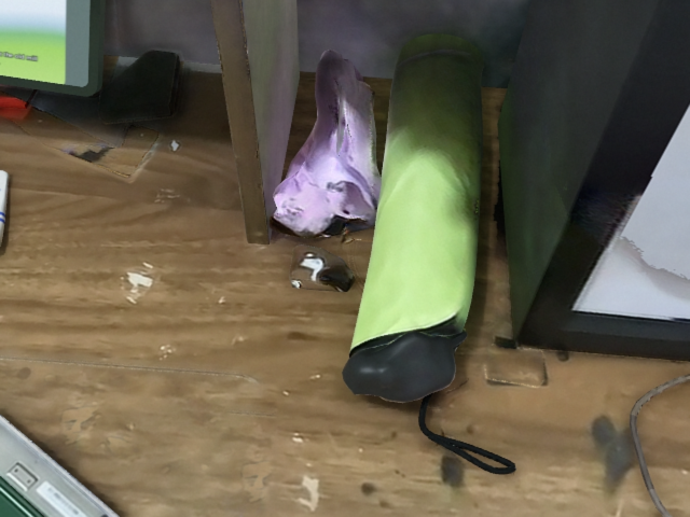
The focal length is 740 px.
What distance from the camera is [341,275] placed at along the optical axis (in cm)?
43.9

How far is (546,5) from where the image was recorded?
0.404 meters

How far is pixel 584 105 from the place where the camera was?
31.8 centimetres

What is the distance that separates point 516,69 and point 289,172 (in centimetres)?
15.8

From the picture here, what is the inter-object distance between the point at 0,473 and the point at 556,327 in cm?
29.6

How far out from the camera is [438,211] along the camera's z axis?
419mm

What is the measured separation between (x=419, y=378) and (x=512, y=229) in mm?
124

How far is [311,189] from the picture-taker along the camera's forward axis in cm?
42.9

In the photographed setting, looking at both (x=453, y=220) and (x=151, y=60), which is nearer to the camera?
(x=453, y=220)

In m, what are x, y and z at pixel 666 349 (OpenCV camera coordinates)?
(0.179, 0.051, 0.412)

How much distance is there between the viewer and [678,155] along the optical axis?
293 millimetres

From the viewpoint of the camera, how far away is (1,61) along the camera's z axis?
0.509 metres

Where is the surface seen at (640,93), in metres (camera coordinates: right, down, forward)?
(0.108, -0.060, 0.270)

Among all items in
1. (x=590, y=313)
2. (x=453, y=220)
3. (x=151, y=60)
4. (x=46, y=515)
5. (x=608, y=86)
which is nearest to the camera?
(x=608, y=86)

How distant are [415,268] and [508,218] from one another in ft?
0.318

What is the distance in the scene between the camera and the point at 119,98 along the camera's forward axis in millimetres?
509

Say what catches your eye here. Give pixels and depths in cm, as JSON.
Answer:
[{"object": "grey usb cable", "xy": [642, 465], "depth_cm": 38.4}, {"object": "green folded umbrella", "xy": [405, 251], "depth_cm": 40.6}]

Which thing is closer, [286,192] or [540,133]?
[540,133]
